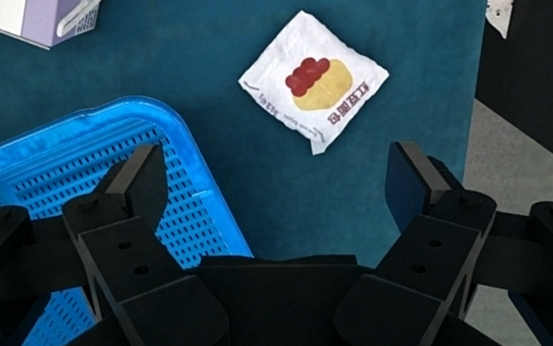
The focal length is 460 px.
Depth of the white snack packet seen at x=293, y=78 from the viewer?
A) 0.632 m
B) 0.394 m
B
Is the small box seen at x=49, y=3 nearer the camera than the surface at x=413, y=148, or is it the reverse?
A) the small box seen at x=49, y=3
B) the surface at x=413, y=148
B
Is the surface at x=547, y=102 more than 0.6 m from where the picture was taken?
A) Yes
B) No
B
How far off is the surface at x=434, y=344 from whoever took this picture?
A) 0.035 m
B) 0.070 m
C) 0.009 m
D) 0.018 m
B
